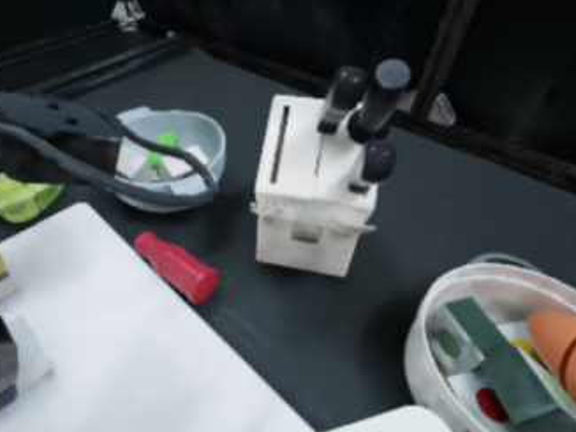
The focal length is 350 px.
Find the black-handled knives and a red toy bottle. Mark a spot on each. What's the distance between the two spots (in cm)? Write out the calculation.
Black-handled knives: at (347, 94), depth ≈ 15.5 cm
Red toy bottle: at (191, 272), depth ≈ 26.0 cm
Difference in the image plane ≈ 12.8 cm
Depth difference = 26.0 − 15.5 = 10.5 cm
Total distance = √(difference in the image plane² + depth difference²) = √(12.8² + 10.5²) = 16.6 cm
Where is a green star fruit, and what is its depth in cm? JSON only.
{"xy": [23, 207], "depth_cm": 32.1}
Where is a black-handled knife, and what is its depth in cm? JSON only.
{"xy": [374, 159], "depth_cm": 14.6}
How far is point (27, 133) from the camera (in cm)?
13.1
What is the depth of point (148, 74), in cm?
55.1
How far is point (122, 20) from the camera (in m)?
0.682
